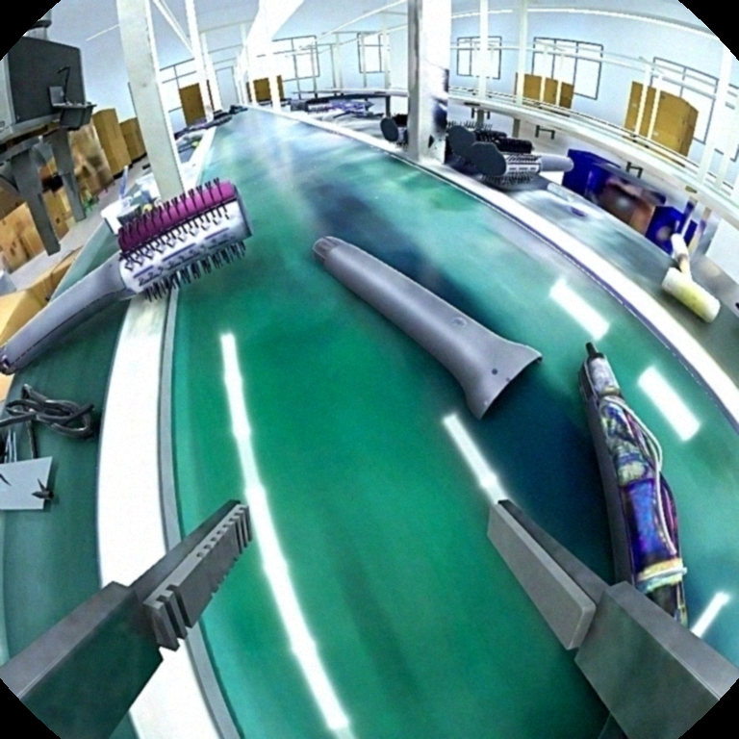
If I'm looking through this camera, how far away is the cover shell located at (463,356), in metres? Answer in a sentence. In this image, the depth of the cover shell located at (463,356) is roughly 0.210 metres.
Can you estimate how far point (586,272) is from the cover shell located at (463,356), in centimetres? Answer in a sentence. From the cover shell located at (463,356) to point (586,272) it is 22.7 centimetres.
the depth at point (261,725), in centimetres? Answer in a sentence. Point (261,725) appears at a camera distance of 8.6 centimetres.
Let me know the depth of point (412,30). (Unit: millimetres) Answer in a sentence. Looking through the camera, point (412,30) is about 353 millimetres away.
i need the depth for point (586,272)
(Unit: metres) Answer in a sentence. Point (586,272) appears at a camera distance of 0.304 metres.
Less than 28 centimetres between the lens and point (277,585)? yes
